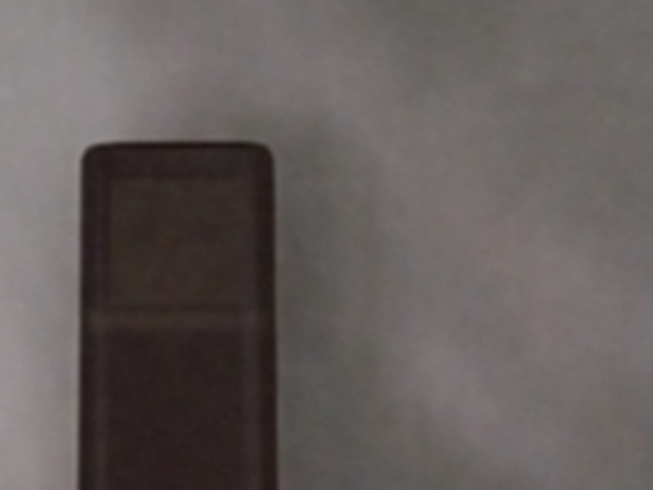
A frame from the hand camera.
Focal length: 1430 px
Q1. Give the depth of point [22, 277] relative to the camera.
A. 168 millimeters
B. 368 millimeters
C. 808 millimeters
A1. A

Q2. What's the length of the vector from the black usb flash drive at [138, 454] to point [311, 230]?
A. 55 millimeters
B. 117 millimeters
A2. A

Q3. For this photo, is point [536, 431] or the black usb flash drive at [138, 454] closer to the camera?
A. the black usb flash drive at [138, 454]
B. point [536, 431]
A3. A

Q4. How far back from the lens is point [69, 71]?
A. 344 millimeters
B. 172 millimeters
A4. B

